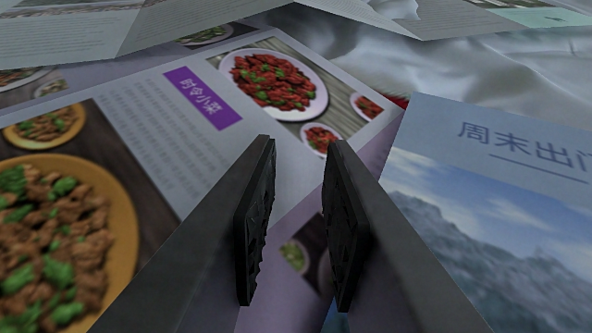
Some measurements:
Roughly how far is the surface at (517, 231) from the surface at (568, 37) in the actual scene? (in inches) Number only. Answer: 12
Roughly how far is the surface at (54, 65) from the surface at (158, 38) in the actual scene? (in inches) Number only. Answer: 3
Roughly how far is the surface at (472, 75) from the surface at (451, 81) in the actual scene? (in inches) Number only. Answer: 1
Need to know the nearer one: the surface at (90, 282) or the surface at (472, 75). Answer: surface at (90, 282)
Quick one: depth of the surface at (568, 37)? (in inches) Number only. Answer: 9
What's the camera depth reading for the surface at (158, 38)? (in inches) Number only. Answer: 6
Camera-to-surface at (517, 231) range? (in inches) Number only. Answer: 3
